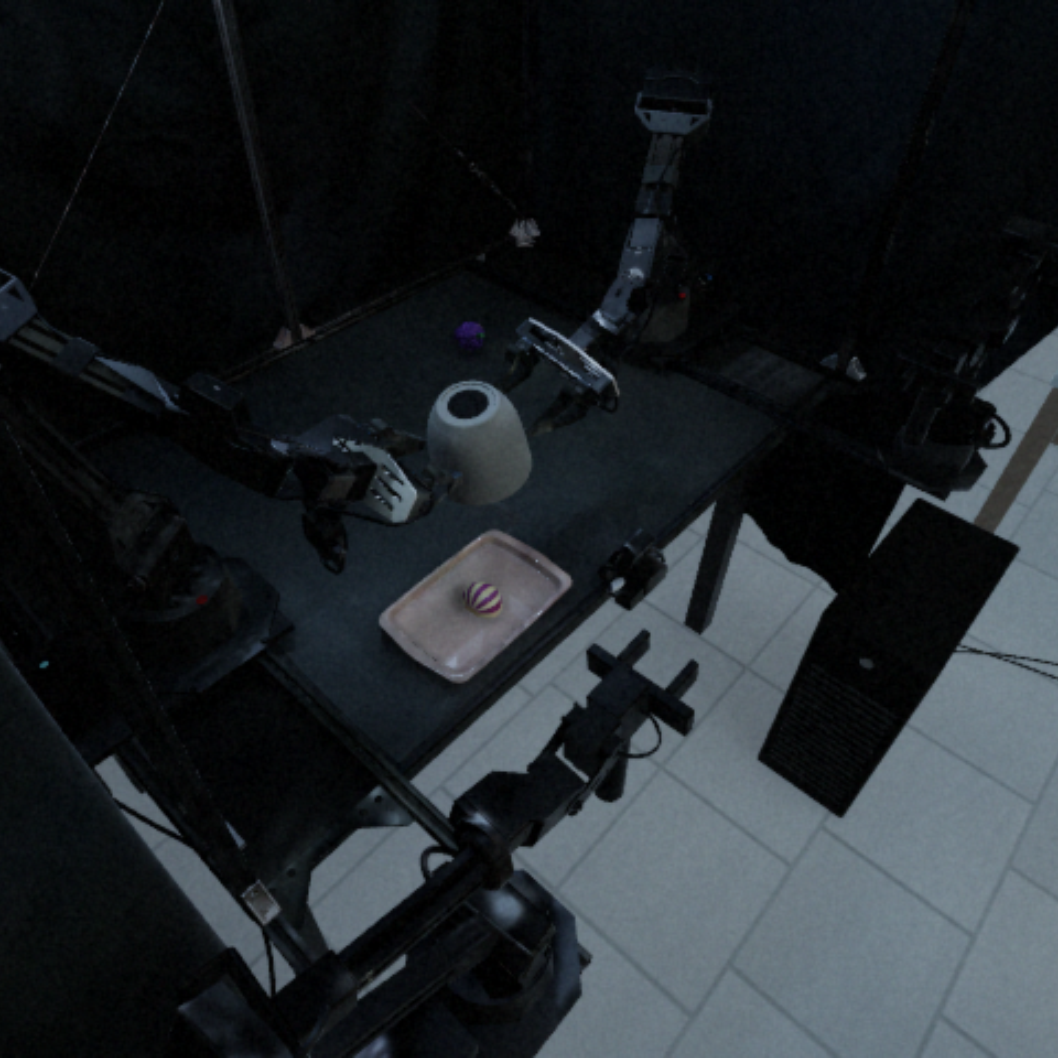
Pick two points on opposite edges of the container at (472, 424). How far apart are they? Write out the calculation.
True size ≈ 14.7 cm
Opposite edges: (456, 383), (495, 502)
Size in pixels = sqrt((495 - 456)^2 + (502 - 383)^2) = 125 px
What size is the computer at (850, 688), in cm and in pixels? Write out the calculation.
True size ≈ 62.5 cm
Opposite edges: (788, 782), (963, 520)
Size in pixels = sqrt((963 - 788)^2 + (782 - 520)^2) = 315 px
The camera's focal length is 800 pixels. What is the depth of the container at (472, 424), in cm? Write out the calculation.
Depth = focal length * true size / size in pixels = 800 * 14.7 / 125 = 94.1 cm
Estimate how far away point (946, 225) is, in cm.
120.9
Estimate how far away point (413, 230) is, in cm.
152.7
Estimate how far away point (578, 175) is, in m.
1.59
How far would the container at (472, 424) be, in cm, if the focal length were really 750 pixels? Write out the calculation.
Depth = focal length * true size / size in pixels = 750 * 14.7 / 125 = 88.2 cm
